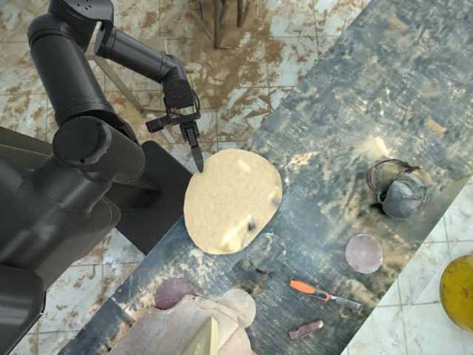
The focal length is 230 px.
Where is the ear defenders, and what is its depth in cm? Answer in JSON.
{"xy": [399, 201], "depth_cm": 70.5}
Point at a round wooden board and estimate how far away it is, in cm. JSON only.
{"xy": [251, 189], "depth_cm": 74.7}
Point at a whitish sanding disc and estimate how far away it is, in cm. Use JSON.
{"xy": [230, 300], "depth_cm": 72.5}
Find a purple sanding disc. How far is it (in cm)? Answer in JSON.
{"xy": [182, 289], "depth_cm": 72.3}
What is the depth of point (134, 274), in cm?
72.5
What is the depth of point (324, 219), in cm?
76.8
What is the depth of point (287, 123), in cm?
80.1
